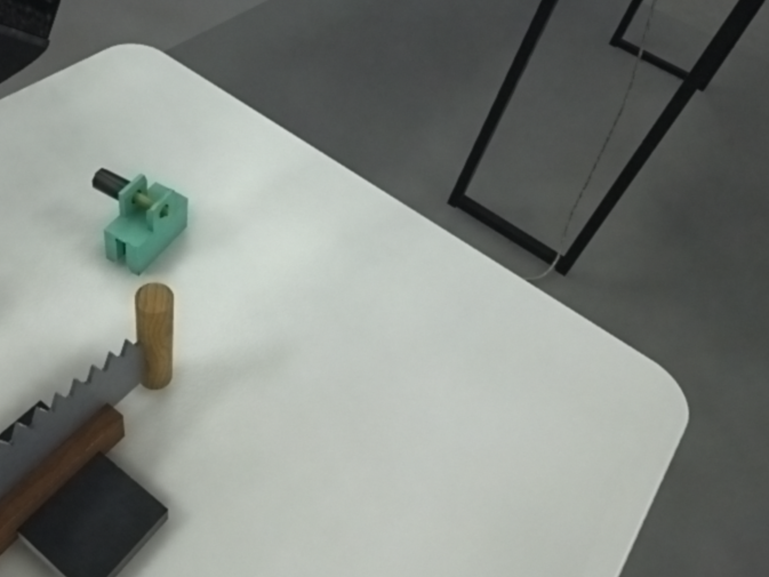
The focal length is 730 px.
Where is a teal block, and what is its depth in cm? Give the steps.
Location: (135, 227)
Endpoints: (125, 259), (165, 186)
Apparent span = √((165 − 125)² + (259 − 186)²) = 83 px
Actual span ≈ 6.5 cm
Depth = focal length × actual span / apparent span = 730 × 6.5 / 83 = 57.2 cm
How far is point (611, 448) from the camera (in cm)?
49.5
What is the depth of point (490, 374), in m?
0.52
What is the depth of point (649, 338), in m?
1.63
